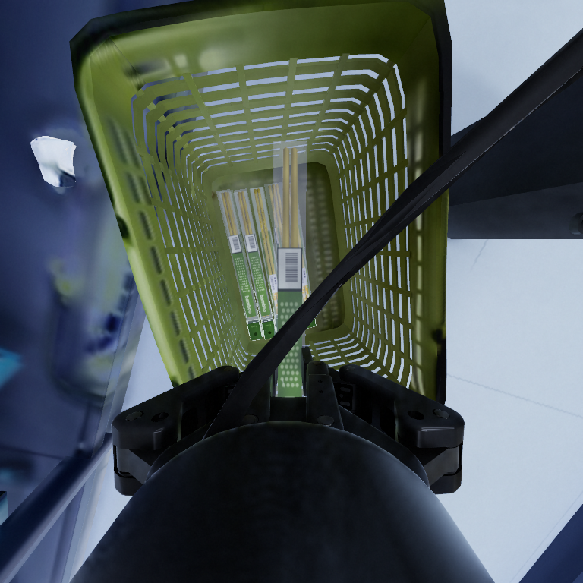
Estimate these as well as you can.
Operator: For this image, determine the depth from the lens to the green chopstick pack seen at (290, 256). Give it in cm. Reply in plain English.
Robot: The estimated depth of the green chopstick pack seen at (290, 256) from the camera is 16.3 centimetres.
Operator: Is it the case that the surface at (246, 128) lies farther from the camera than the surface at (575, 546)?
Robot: no
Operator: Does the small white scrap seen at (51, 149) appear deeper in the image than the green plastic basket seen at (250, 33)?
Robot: yes
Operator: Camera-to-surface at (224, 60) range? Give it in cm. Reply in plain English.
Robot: From the look of it, the surface at (224, 60) is 18.7 centimetres from the camera.
